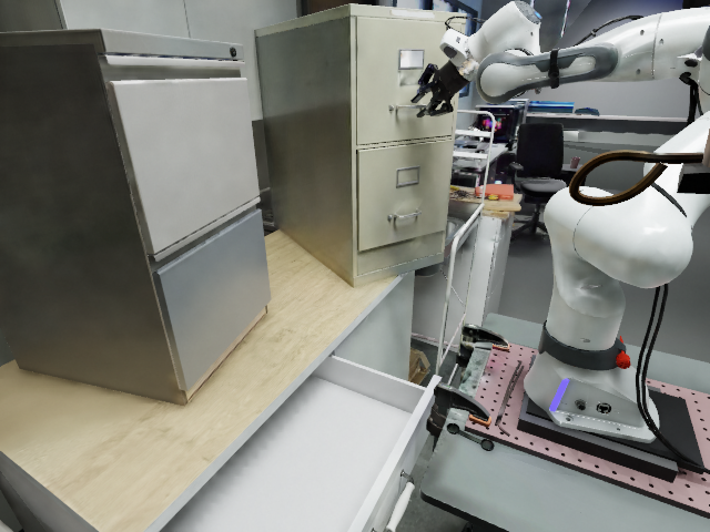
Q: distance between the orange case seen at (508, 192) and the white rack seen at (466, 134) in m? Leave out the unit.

0.54

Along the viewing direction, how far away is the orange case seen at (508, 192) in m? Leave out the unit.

2.22

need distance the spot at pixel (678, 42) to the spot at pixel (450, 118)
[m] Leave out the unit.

0.62

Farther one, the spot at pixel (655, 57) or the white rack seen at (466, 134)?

white rack seen at (466, 134)

